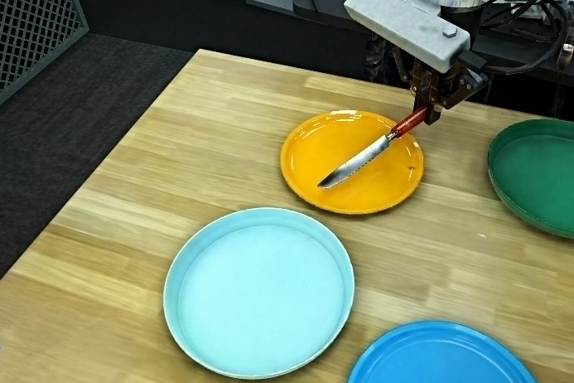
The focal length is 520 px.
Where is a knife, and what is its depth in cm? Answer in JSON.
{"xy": [359, 160], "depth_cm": 61.5}
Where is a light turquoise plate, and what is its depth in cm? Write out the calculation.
Position in the image: (239, 319)
Edge pixels: (193, 358), (325, 226)
Apparent size = √((325 − 193)² + (358 − 226)²) = 187 px
True size ≈ 18.3 cm
Distance from the camera = focal length × true size / apparent size = 520 × 18.3 / 187 = 50.9 cm
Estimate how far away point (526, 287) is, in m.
0.531
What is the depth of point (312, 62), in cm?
202.9
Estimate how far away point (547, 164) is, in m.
0.650
